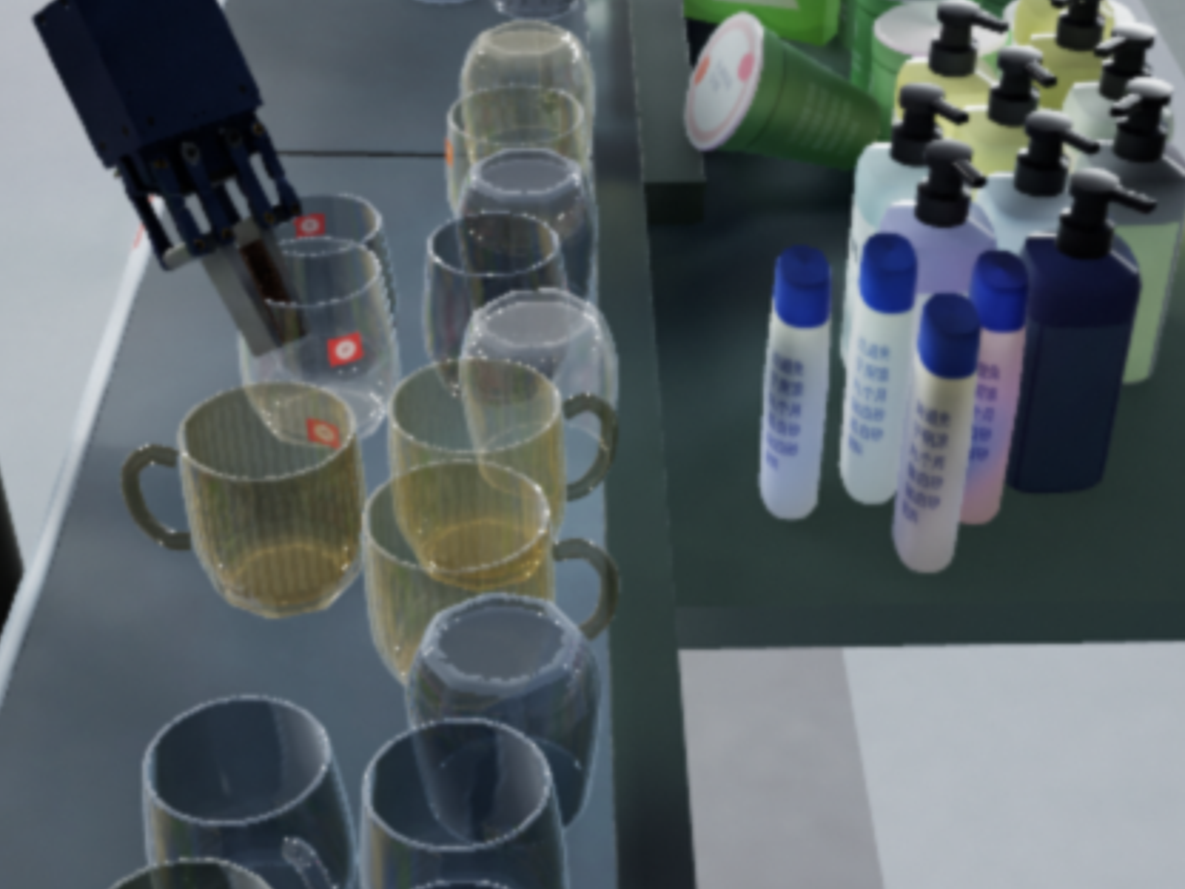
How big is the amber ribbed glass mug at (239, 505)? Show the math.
Real size ~ 12.1 cm
Edge pixels: (137, 526), (364, 480)
Size in pixels = sqrt((364 - 137)**2 + (526 - 480)**2) = 232 px
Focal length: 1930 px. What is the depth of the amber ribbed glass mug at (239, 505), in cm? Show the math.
Depth = focal length * real size / size in pixels = 1930 * 12.1 / 232 = 100.7 cm
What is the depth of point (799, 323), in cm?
101.1
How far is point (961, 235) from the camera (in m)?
1.055
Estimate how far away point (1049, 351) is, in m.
1.048
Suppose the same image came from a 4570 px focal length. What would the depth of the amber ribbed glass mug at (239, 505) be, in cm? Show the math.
Depth = focal length * real size / size in pixels = 4570 * 12.1 / 232 = 238.3 cm
